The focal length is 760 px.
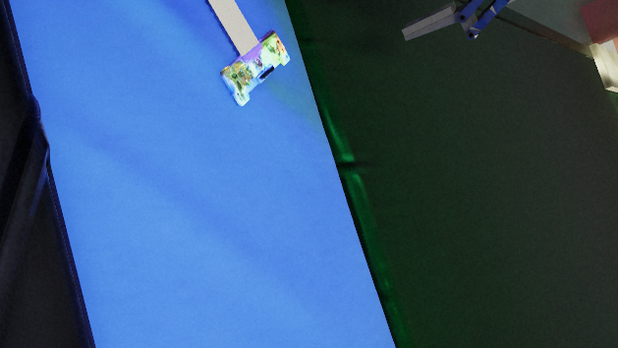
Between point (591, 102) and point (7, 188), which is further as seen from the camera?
point (591, 102)

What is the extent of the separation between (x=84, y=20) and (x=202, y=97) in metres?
0.12

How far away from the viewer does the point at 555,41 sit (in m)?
1.96

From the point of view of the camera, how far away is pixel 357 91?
869mm

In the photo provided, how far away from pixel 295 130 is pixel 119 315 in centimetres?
28.3

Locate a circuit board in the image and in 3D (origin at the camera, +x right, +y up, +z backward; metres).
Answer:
(266,49), at (-0.038, 0.111, -0.678)

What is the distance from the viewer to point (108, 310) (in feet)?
1.43

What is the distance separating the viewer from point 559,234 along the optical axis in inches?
54.66

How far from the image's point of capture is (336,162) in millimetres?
789

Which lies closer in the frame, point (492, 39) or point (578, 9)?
point (492, 39)

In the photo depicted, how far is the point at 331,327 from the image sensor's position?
0.62m

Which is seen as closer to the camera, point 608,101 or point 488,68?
point 488,68

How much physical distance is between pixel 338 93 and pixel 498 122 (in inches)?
21.96

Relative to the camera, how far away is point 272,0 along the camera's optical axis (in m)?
0.72

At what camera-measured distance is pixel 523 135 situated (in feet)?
4.62

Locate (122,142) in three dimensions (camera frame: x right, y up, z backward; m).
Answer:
(-0.121, 0.021, -0.492)

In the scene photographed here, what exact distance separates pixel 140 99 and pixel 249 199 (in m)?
0.12

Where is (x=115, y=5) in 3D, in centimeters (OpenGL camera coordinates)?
(-13.7, 11.9, -53.4)
